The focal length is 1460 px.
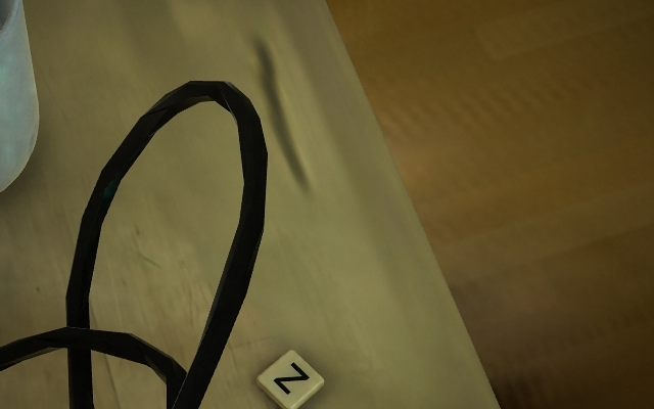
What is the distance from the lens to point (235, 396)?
558 mm

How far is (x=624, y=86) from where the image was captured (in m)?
1.827

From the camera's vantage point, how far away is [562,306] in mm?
1652

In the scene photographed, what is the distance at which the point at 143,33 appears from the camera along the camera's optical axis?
2.140 ft

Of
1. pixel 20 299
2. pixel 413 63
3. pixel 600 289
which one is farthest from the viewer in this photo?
pixel 413 63

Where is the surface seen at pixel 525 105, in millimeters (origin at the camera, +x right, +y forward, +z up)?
(245, 1802, 122)

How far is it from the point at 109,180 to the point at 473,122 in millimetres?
1448

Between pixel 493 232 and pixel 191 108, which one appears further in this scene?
pixel 493 232

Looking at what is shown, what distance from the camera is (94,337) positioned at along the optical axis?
31.9 cm

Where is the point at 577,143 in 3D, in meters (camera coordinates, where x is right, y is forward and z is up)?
(0.305, 1.775, 0.074)

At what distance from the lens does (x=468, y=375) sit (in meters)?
0.569

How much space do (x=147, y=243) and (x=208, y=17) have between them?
0.122 m

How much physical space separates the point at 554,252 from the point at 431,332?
44.65 inches

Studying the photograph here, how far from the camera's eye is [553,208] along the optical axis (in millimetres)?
1723

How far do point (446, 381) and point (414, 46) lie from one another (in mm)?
1306

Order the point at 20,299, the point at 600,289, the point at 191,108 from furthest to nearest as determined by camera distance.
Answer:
1. the point at 600,289
2. the point at 191,108
3. the point at 20,299

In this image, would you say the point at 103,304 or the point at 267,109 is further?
the point at 267,109

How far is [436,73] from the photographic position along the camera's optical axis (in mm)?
1823

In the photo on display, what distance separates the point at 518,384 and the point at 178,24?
1.018 meters

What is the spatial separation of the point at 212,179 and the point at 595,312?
110.4 centimetres

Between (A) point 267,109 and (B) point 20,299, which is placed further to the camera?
(A) point 267,109

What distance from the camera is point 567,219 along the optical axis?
171.6 cm

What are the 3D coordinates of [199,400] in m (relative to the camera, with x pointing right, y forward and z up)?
(-0.025, 0.284, -0.038)
